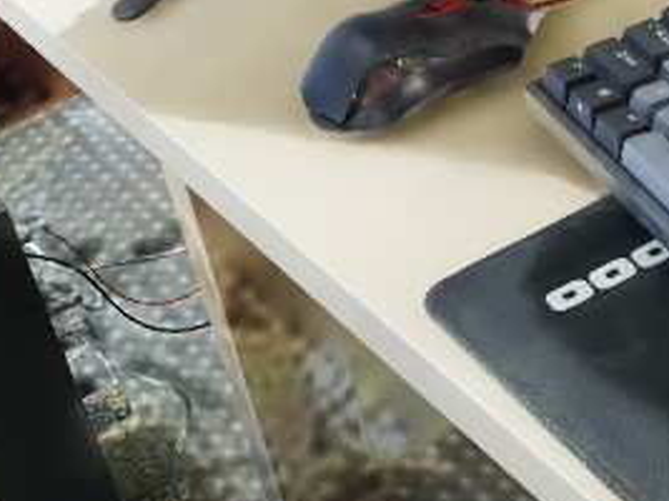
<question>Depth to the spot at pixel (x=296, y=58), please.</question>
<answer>About 37.2 in</answer>
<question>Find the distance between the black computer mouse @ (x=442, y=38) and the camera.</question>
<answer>About 34.4 in</answer>
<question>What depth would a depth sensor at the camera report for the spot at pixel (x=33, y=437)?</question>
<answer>About 62.4 in</answer>
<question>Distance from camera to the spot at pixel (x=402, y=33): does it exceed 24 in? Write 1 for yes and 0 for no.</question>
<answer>1</answer>
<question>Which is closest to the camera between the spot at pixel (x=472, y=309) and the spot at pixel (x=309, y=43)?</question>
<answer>The spot at pixel (x=472, y=309)</answer>
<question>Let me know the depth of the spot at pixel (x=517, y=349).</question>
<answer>About 29.4 in</answer>
